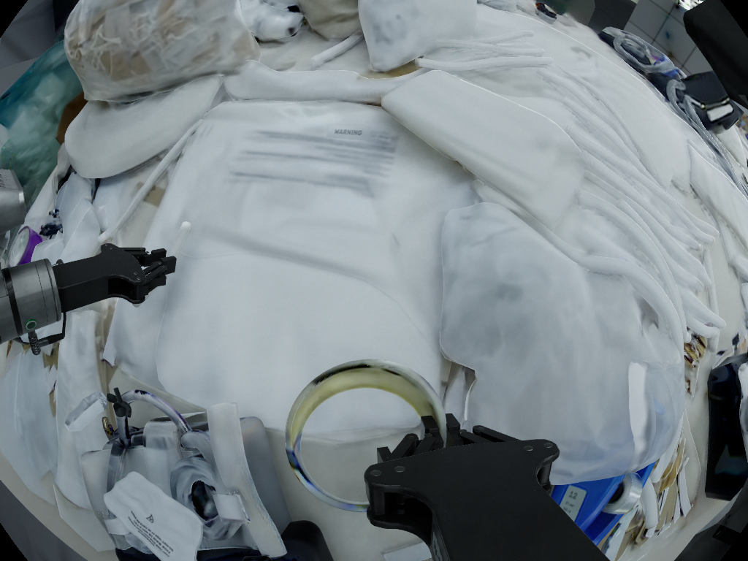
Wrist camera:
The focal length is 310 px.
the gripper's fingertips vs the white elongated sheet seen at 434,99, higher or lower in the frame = Lower
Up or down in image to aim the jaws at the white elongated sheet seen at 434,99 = Up
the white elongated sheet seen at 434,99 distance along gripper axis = 0.160 metres
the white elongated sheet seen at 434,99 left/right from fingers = Right by 0.046 metres
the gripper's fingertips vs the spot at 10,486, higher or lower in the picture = Higher
